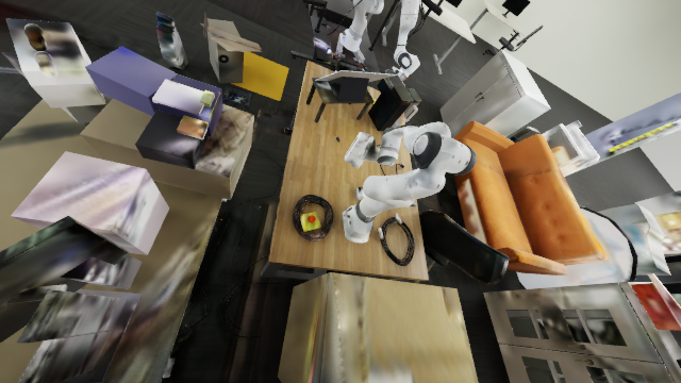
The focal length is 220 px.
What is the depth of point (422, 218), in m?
1.526
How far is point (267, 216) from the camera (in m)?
1.839
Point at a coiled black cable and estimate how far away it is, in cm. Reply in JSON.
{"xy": [394, 260], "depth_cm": 124.9}
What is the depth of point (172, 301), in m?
0.793
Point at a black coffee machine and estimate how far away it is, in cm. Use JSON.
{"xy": [389, 107], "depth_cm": 156.8}
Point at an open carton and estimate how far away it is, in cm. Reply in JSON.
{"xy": [228, 46], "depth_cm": 190.6}
